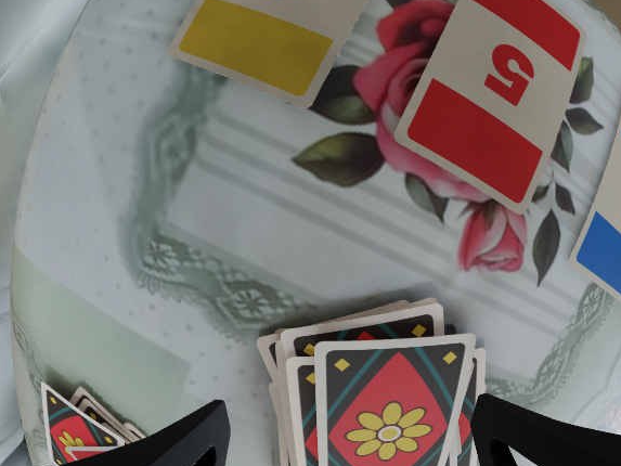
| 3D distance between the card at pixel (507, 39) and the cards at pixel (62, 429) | 27 centimetres. |
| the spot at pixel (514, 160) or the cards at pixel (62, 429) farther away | The cards at pixel (62, 429). |
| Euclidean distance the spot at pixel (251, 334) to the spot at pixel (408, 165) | 8 centimetres. |
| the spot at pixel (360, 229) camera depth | 10 centimetres. |
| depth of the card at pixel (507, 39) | 9 centimetres. |
